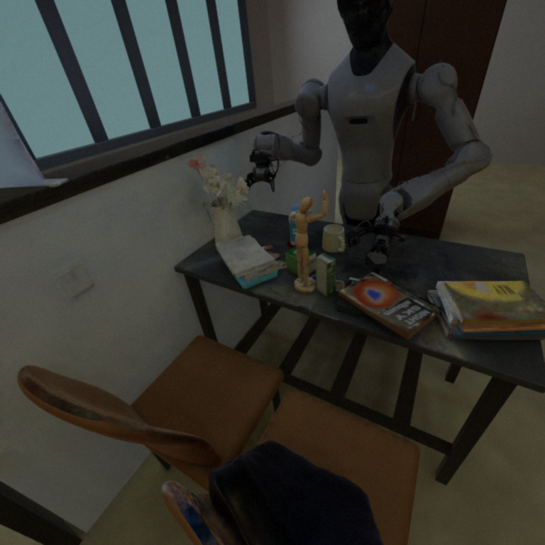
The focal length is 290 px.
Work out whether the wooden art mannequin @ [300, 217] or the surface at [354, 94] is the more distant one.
The surface at [354, 94].
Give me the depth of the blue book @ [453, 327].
Approx. 0.746 m.
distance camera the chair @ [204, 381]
Approx. 1.074 m.
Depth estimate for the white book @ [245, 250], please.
Approx. 1.076 m.
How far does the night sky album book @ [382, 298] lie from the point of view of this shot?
Approx. 0.845 m.
